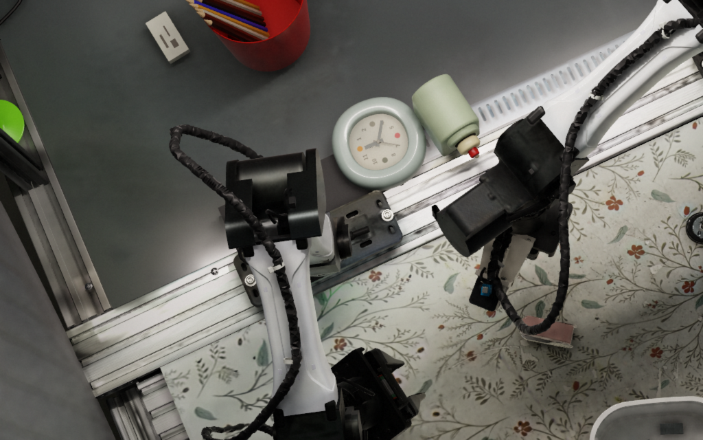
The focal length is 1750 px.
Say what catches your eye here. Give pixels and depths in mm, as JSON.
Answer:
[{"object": "pencil", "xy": [218, 7], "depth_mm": 2082}, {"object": "pale green clock", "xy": [386, 131], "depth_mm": 2118}, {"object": "green bottle", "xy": [432, 112], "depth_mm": 2068}, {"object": "white eraser", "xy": [169, 40], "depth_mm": 2193}]

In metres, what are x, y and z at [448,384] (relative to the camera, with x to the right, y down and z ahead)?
(0.116, 0.196, 2.085)

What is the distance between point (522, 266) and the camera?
210.7 centimetres

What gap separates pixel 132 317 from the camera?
213.7cm

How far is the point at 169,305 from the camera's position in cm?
213.6

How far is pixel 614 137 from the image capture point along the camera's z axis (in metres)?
2.13

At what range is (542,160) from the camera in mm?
1752

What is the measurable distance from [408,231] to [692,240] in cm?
34.0

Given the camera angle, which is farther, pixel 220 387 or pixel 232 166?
pixel 220 387

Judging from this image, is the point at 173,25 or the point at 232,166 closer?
the point at 232,166

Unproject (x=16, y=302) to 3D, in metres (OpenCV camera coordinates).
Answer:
(-0.351, 0.087, 1.835)

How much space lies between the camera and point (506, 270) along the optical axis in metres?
1.91

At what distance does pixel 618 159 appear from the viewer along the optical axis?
6.963 ft

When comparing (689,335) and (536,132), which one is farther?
(689,335)

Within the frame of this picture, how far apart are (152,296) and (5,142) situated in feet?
0.89

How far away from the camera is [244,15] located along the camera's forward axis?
7.025ft

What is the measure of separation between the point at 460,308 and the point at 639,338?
0.707 ft

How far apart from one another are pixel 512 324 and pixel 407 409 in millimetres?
248
